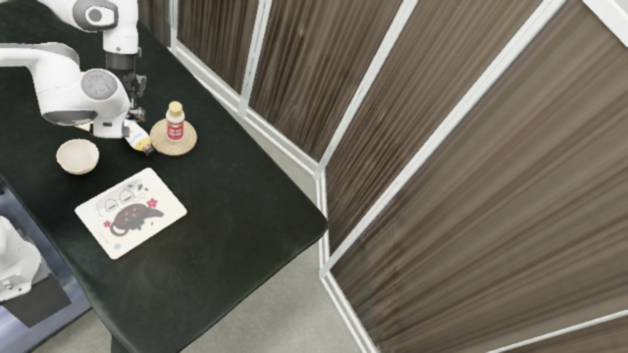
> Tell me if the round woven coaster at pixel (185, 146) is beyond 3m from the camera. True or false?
False.
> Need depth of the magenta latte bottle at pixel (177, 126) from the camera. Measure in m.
Roughly 1.51m.
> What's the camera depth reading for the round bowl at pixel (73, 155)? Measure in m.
Roughly 1.47m.
